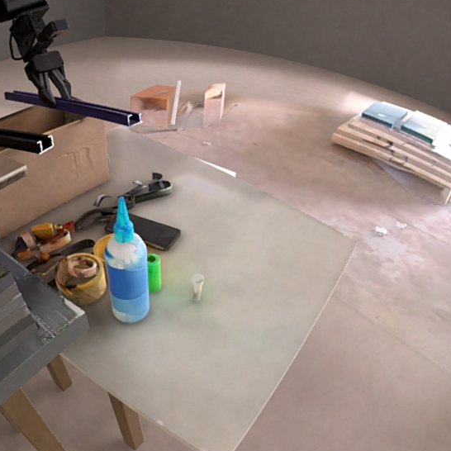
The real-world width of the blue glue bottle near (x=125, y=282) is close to 5.9 cm.
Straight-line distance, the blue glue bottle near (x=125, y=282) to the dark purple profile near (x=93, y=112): 41.5 cm.
